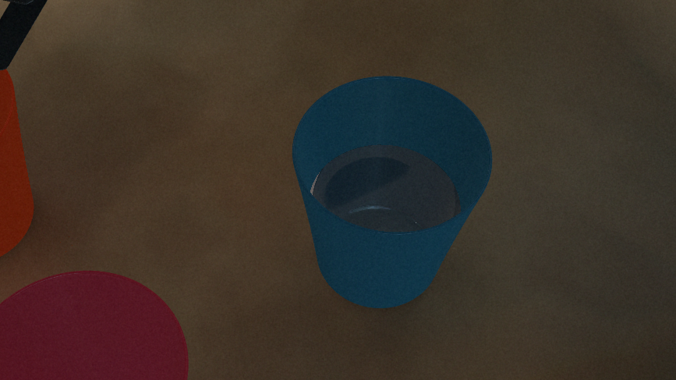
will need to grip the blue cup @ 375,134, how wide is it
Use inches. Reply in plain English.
About 3.0 inches.
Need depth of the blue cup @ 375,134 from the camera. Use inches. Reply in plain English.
About 16.2 inches.
